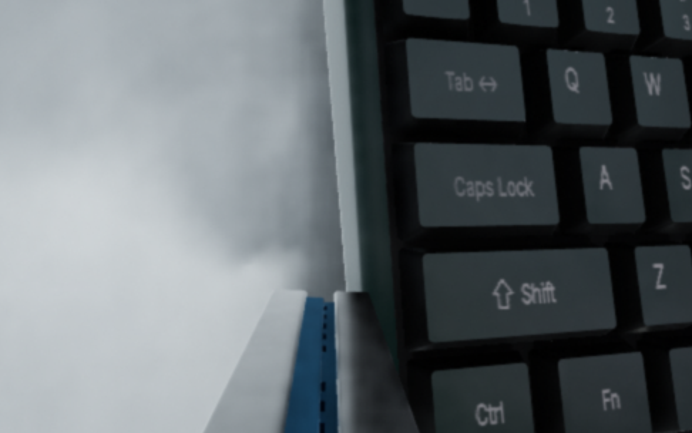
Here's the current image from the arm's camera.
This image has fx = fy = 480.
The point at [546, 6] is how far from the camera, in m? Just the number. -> 0.097
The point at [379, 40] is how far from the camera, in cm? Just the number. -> 9.1
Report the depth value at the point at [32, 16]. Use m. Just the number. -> 0.117
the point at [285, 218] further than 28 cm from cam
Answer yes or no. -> No
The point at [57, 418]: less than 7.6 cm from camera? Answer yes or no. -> No
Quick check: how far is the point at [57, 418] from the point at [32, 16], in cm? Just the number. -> 9.8
